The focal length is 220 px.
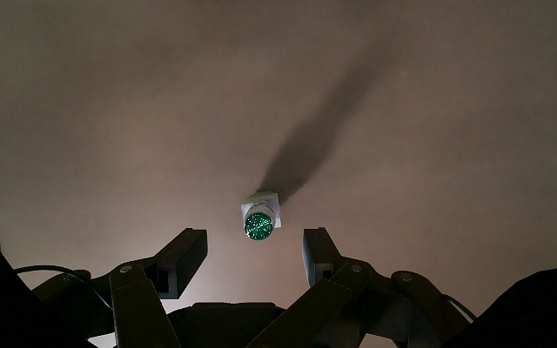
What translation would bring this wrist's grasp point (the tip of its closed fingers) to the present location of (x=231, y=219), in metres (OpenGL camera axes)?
(-0.041, -0.009, -0.100)

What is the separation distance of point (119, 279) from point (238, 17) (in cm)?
26.5

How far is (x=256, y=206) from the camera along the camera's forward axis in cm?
19.5

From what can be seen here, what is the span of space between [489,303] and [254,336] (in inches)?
14.57

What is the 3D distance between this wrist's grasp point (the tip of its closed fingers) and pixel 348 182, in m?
0.14

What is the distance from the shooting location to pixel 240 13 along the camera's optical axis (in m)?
0.24

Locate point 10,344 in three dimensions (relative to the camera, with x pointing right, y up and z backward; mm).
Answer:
(-14, -9, -12)

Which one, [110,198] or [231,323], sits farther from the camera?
[110,198]

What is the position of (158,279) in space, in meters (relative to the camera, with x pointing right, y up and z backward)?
(-0.059, -0.052, -0.107)

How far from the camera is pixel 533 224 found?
0.27 m

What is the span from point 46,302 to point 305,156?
0.733 feet

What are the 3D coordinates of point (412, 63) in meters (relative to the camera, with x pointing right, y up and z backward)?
(0.152, 0.125, -0.245)

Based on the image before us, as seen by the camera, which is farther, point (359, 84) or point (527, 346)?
point (359, 84)

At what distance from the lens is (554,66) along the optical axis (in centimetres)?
24.6

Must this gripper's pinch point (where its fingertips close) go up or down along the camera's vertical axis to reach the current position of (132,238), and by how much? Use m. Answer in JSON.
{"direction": "down", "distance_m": 0.034}

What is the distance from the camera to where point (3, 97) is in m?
0.25

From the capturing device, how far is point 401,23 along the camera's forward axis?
24.1 cm

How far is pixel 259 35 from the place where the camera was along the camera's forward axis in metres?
0.24

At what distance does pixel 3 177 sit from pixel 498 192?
59.6cm

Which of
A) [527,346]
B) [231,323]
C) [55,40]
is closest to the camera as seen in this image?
[527,346]

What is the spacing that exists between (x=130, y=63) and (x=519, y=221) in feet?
1.63

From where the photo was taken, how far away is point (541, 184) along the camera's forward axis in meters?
0.26

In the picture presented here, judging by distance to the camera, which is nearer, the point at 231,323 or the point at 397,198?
the point at 231,323

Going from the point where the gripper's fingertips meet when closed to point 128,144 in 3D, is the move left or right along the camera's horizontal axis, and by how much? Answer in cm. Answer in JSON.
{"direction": "left", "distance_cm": 16.1}

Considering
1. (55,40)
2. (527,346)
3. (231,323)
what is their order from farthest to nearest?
(55,40) → (231,323) → (527,346)

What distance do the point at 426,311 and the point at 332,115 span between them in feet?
0.70

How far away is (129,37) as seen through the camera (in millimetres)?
242
